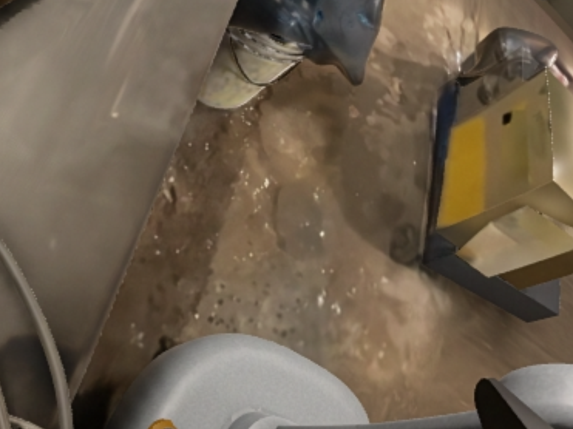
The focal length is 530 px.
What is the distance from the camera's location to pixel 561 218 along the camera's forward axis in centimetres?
124.9

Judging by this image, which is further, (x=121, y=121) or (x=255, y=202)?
(x=255, y=202)

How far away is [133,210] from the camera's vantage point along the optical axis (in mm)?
274

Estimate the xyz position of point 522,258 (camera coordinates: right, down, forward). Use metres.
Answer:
(0.557, 0.113, 1.170)

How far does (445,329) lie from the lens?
167.3 centimetres

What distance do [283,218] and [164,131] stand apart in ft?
3.807

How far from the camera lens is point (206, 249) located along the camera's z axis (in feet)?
4.274

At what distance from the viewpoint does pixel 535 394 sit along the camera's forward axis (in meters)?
0.412

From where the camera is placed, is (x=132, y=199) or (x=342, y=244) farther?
(x=342, y=244)

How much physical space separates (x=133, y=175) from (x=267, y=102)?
4.296 feet

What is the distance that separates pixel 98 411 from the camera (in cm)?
104.8

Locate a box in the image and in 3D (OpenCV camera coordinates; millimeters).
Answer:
[527, 158], at (617, -123, 1258)

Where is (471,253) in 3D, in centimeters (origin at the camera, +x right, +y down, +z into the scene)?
(44.1, 9.9, 121.3)

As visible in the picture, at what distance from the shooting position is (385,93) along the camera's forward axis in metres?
1.860

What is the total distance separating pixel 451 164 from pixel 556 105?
14.62 inches

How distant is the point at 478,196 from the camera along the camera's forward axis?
4.492ft

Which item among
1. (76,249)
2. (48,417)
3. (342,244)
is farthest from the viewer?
(342,244)

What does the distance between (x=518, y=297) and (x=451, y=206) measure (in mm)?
473
